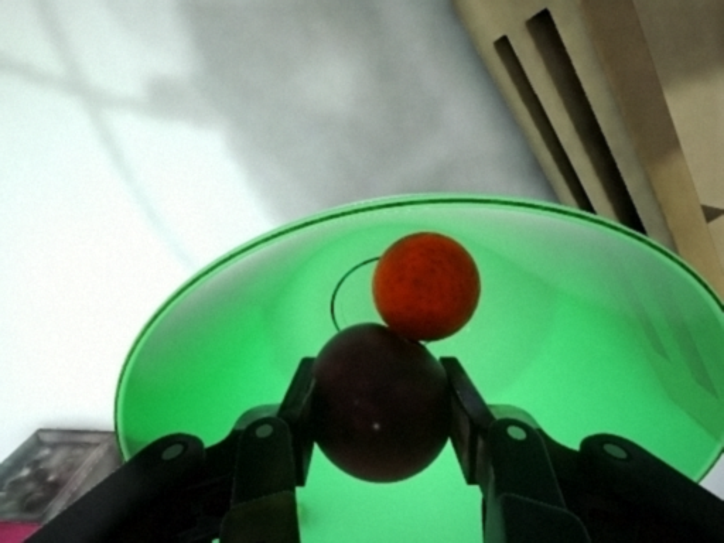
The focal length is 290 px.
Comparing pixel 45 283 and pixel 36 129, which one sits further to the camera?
pixel 45 283

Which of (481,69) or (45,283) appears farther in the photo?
(45,283)

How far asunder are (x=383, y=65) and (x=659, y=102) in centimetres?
8.1

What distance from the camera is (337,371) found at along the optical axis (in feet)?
0.297

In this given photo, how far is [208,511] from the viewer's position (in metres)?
0.063

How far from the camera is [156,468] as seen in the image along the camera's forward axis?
0.194 feet

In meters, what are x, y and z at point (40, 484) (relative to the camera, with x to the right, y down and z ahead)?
(-0.191, 0.126, 0.170)

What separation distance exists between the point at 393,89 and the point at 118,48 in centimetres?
10.0

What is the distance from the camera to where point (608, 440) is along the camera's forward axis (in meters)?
0.065

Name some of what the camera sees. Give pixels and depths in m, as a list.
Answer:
- dark red fruit (359,400): 0.084 m
- red toy (417,275): 0.093 m

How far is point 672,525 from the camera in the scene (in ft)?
0.166

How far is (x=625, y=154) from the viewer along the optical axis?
0.241 ft

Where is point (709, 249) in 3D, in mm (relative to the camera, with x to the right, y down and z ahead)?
(98, -6, 80)

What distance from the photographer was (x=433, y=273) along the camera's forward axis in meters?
0.094

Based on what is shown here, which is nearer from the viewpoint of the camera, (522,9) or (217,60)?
(522,9)

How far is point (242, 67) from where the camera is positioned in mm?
105

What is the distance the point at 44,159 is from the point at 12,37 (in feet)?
0.135

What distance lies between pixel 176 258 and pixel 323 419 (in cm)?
10.8
